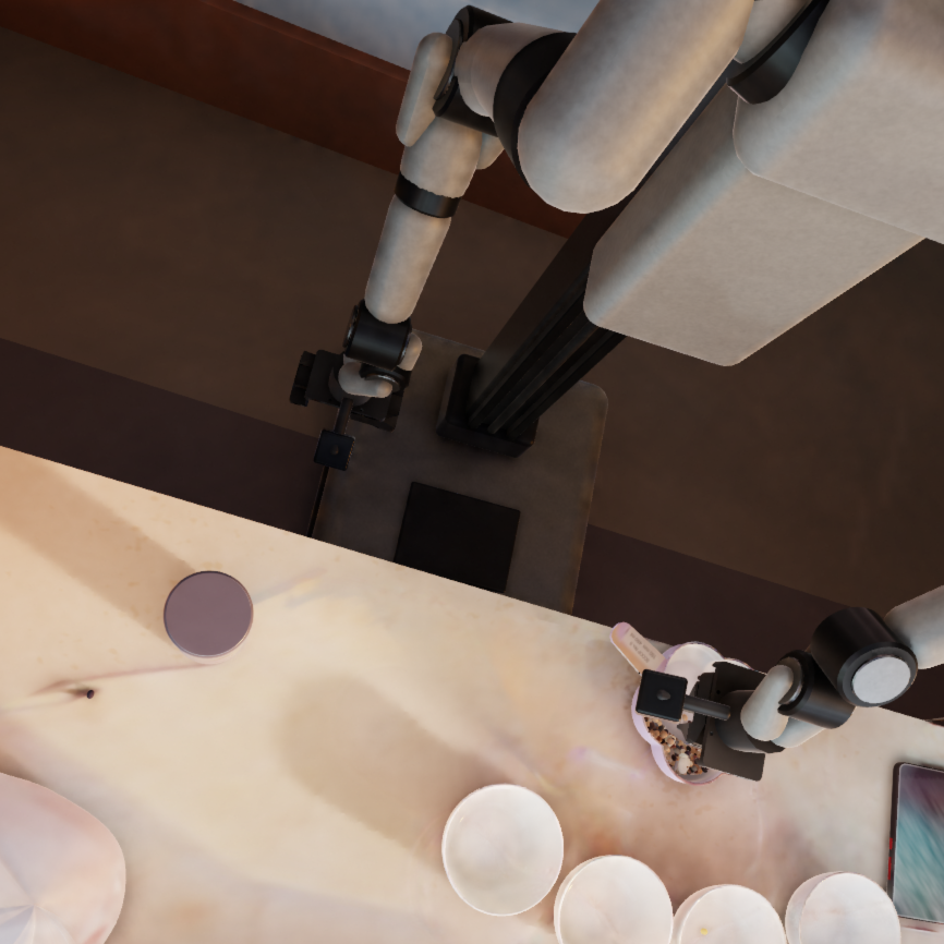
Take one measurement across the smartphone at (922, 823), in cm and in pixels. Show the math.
True size ≈ 16.4 cm
Endpoints: (917, 919), (925, 766)
Apparent size = √((925 - 917)² + (919 - 766)²) = 153 px
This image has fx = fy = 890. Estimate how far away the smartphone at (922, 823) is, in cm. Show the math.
Depth = focal length · true size / apparent size = 890 · 16.4 / 153 = 95.4 cm
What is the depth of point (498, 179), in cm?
178.0
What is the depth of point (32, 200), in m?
1.66
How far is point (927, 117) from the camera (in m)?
0.48
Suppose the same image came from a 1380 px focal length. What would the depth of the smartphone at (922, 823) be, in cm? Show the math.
Depth = focal length · true size / apparent size = 1380 · 16.4 / 153 = 147.9 cm
